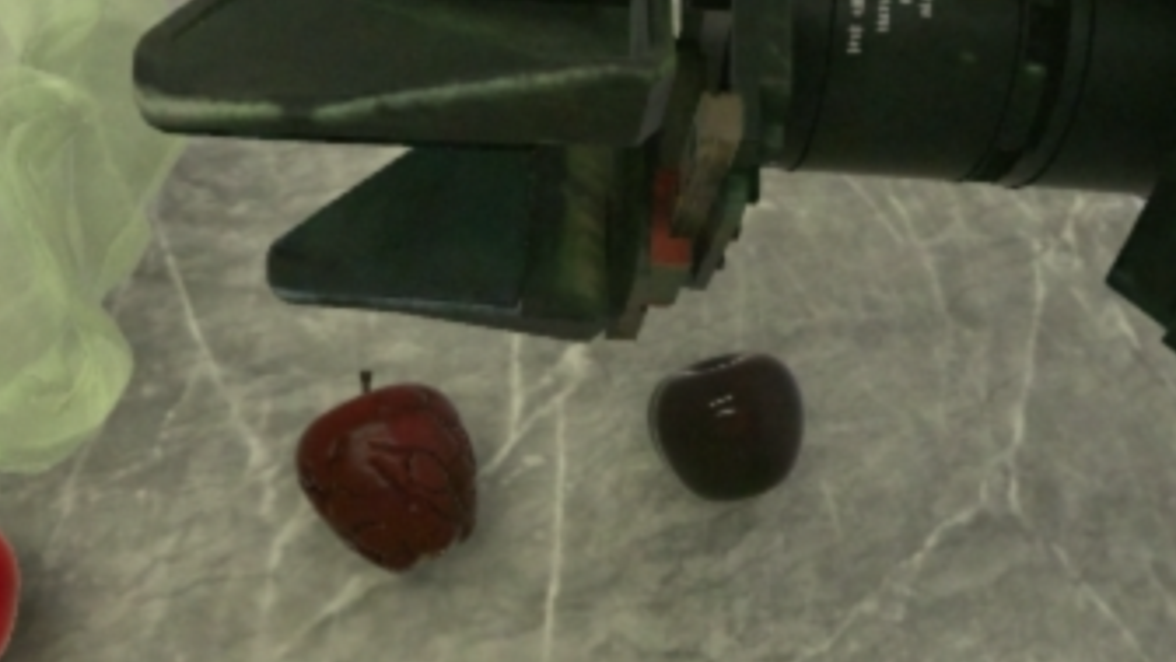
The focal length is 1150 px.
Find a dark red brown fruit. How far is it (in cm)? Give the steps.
Position in the image: (411, 457)
Edge pixels: (332, 408), (467, 542)
Apparent span = √((467 - 332)² + (542 - 408)²) = 190 px
Physical span ≈ 7.1 cm
Distance = focal length · physical span / apparent span = 1150 · 7.1 / 190 = 43.0 cm
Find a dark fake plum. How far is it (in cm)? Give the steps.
Position in the image: (729, 411)
Edge pixels: (658, 452), (804, 403)
Apparent span = √((804 - 658)² + (452 - 403)²) = 154 px
Physical span ≈ 6.3 cm
Distance = focal length · physical span / apparent span = 1150 · 6.3 / 154 = 47.0 cm
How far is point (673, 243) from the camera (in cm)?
23.5
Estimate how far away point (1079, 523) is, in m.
0.552
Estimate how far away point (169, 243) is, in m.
0.502
